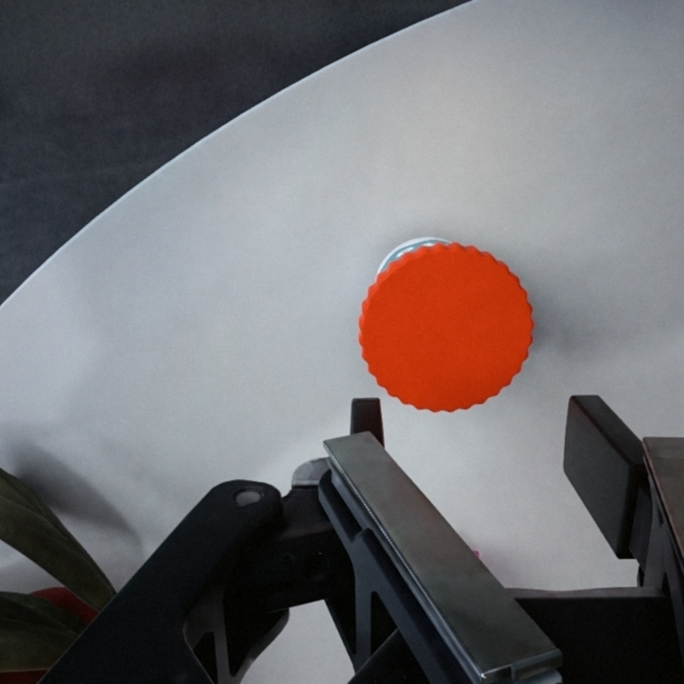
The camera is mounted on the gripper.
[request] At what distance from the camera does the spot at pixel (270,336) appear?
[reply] Approximately 25.3cm.
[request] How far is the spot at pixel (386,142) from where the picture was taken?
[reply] It's about 23.0cm away.
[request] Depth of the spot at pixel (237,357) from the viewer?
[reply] I'd say 25.6cm.
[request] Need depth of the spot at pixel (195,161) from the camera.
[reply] The camera is 23.2cm from the spot at pixel (195,161).
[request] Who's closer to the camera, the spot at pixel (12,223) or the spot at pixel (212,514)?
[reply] It looks like the spot at pixel (212,514) is nearer.
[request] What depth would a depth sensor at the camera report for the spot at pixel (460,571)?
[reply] I'd estimate 8.4cm.
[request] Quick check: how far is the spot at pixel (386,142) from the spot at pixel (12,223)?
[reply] About 93.8cm, straight-line.
